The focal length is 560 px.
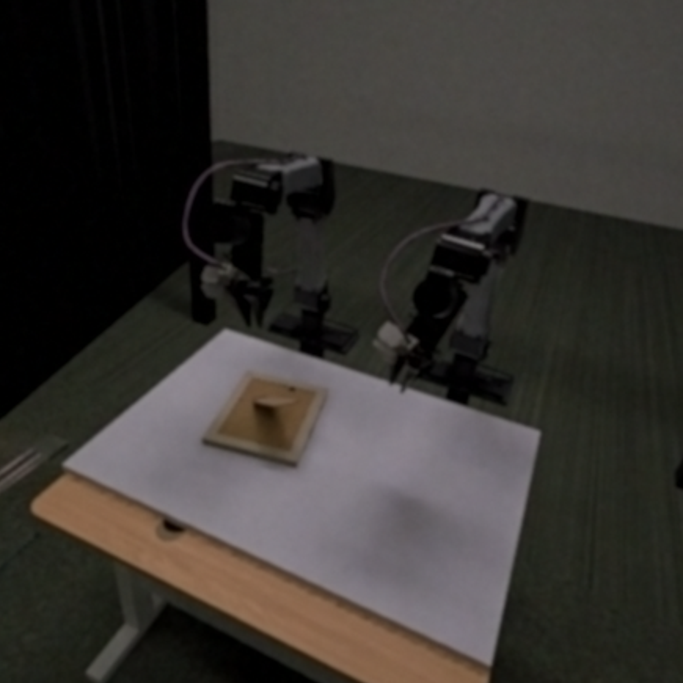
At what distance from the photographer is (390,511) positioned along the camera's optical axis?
989 mm

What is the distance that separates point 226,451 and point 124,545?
25.6 cm

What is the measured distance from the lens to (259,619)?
80.7 centimetres

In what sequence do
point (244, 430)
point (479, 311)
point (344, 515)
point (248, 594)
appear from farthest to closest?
point (479, 311), point (244, 430), point (344, 515), point (248, 594)

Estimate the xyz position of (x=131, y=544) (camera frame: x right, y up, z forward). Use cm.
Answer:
(-34.5, -33.3, 88.9)

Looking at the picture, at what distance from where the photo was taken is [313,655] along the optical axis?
77.2cm

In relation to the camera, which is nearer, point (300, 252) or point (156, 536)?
point (156, 536)

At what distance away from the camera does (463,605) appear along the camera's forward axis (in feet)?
2.783

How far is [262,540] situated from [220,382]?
44.6cm

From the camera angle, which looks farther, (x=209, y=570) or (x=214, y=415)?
(x=214, y=415)

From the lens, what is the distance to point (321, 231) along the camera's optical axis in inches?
49.32

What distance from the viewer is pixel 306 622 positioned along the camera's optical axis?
2.664 ft

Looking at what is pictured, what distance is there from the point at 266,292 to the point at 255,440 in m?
0.290

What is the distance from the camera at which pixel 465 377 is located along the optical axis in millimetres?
1313

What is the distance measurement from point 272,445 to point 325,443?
11.2 centimetres

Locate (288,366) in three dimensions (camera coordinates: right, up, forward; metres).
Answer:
(-0.128, -0.060, 1.334)

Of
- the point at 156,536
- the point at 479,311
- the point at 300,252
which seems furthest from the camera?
the point at 300,252

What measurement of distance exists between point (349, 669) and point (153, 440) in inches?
21.92

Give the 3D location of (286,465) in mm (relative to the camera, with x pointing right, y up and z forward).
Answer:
(-105, -237, 1052)

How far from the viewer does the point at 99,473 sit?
98.7cm

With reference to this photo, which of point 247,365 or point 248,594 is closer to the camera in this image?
point 248,594

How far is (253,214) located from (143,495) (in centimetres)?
53.0

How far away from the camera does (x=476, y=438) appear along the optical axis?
1181 mm
